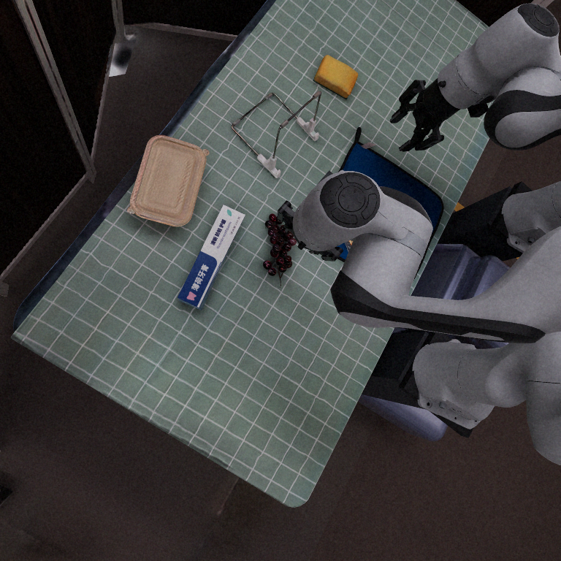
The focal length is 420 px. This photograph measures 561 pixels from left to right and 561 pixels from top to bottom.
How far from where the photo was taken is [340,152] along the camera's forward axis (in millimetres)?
1050

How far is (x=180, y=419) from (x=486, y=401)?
1.978 feet

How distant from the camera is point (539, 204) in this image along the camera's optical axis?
103.1 centimetres

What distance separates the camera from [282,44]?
3.461ft

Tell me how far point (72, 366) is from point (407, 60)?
112.3cm

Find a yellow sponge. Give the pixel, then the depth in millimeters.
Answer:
(344, 79), 1044 millimeters

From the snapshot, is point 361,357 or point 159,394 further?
point 361,357

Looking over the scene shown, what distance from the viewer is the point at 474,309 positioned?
454mm

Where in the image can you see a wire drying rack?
(271, 165)

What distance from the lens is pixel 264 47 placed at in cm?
104.0

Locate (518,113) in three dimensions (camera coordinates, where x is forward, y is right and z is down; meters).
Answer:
(0.657, 0.372, -0.261)

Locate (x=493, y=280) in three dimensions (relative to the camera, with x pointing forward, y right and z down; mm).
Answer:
(1074, 543, -1)

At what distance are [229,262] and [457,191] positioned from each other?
0.646 m

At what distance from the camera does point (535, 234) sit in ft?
3.512

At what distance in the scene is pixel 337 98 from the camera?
3.515 ft

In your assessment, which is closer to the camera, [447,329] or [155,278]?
[447,329]

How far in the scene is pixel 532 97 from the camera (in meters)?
0.646

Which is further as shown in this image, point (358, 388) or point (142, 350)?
point (358, 388)

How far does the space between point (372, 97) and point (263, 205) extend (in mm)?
432
